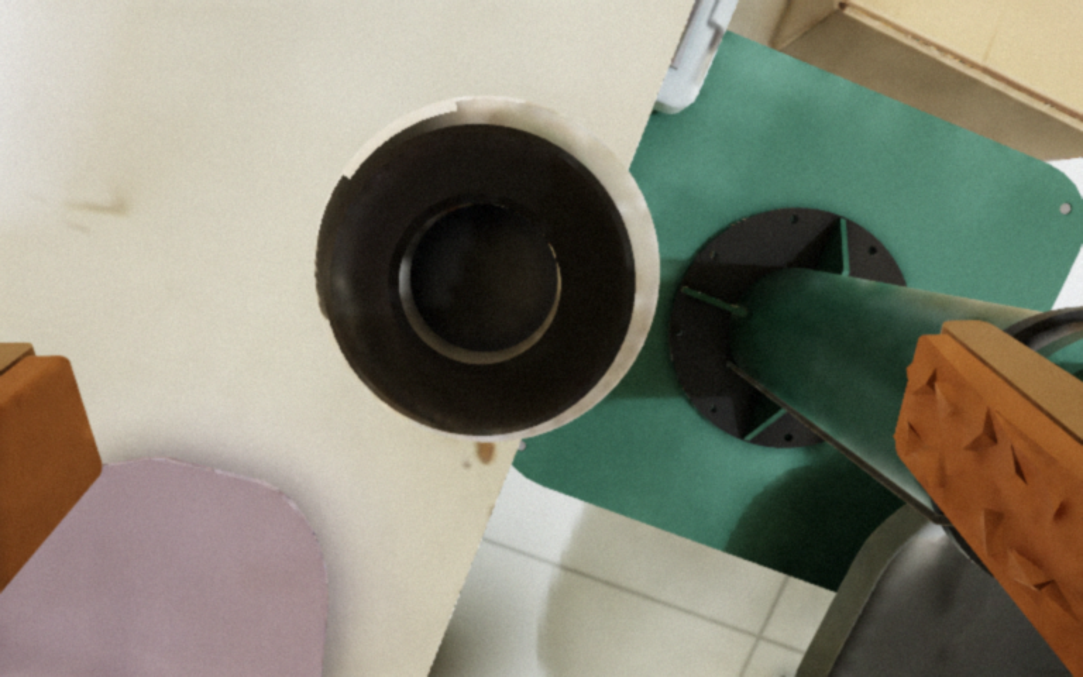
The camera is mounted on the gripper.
Give me the width of the thread cone, please.
=> Approximately 41mm
